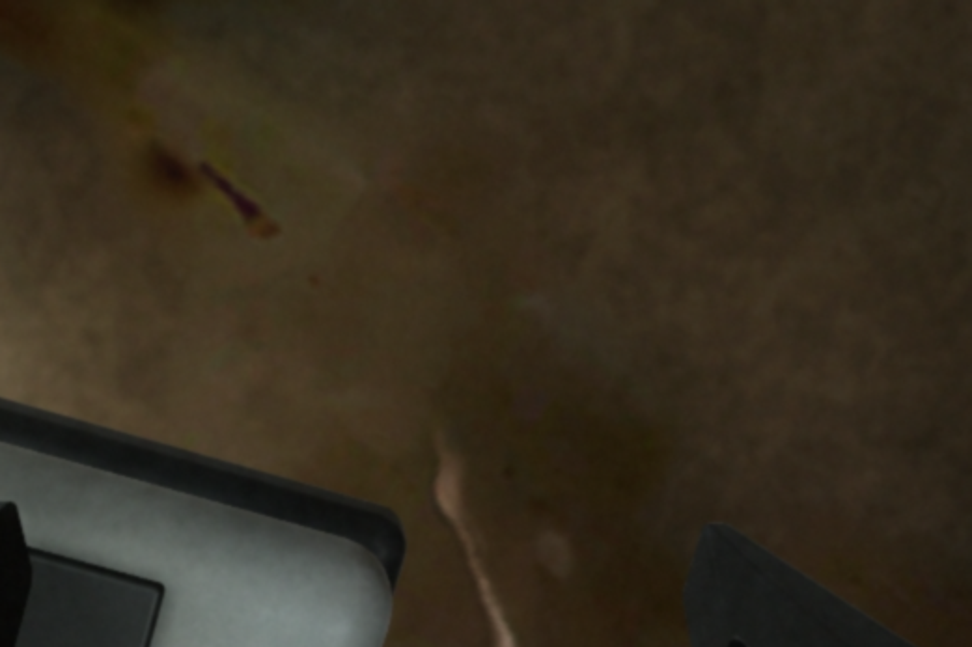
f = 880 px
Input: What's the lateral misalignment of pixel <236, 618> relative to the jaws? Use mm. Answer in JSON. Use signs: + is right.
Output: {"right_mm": -83}
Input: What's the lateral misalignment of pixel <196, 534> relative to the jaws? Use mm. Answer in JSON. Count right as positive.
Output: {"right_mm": -108}
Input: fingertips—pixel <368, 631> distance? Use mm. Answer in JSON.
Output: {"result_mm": 433}
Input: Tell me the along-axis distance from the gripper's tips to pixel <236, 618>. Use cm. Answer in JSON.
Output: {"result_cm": 27}
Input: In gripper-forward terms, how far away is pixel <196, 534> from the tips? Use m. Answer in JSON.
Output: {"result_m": 0.31}
